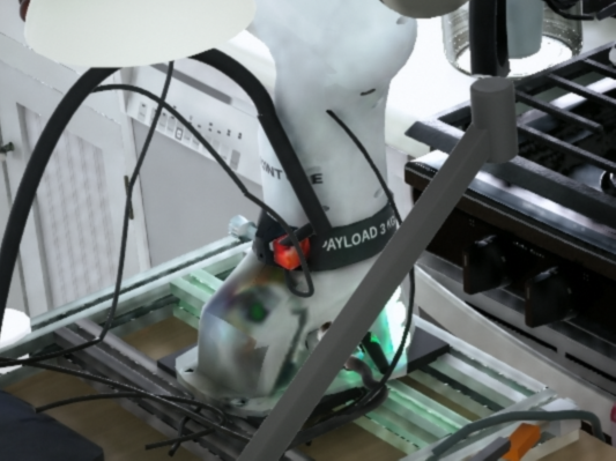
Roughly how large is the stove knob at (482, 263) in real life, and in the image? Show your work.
Real size ≈ 5.1 cm
Edge pixels: (462, 269), (513, 256)
Size in pixels = √((513 - 462)² + (269 - 256)²) = 53 px
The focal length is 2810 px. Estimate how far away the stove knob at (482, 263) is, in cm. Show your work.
Distance = focal length · real size / size in pixels = 2810 · 5.1 / 53 = 270.4 cm
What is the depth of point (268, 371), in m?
2.438
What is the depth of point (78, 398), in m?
2.488
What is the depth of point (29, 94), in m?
3.734
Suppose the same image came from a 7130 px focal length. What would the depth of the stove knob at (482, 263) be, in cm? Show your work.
Distance = focal length · real size / size in pixels = 7130 · 5.1 / 53 = 686.1 cm
